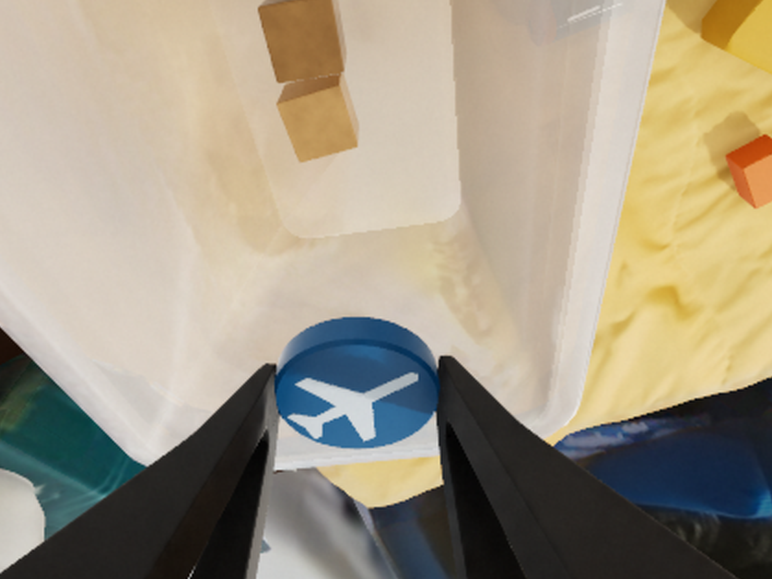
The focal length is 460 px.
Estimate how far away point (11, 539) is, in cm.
29.6
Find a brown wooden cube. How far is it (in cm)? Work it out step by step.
Pixel: (327, 98)
Opposite edges: (284, 126), (353, 106)
Span in the image = sqrt((353 - 284)**2 + (126 - 106)**2) = 72 px
True span ~ 3.4 cm
Depth = focal length * true span / span in the image = 460 * 3.4 / 72 = 21.7 cm
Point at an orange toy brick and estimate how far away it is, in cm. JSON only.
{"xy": [752, 181], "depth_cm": 24.7}
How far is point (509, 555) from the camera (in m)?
0.09
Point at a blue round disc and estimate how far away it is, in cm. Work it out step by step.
Pixel: (382, 367)
Opposite edges: (274, 383), (438, 383)
Span in the image = 438 - 274 = 164 px
True span ~ 3.7 cm
Depth = focal length * true span / span in the image = 460 * 3.7 / 164 = 10.4 cm
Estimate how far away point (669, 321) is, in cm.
33.8
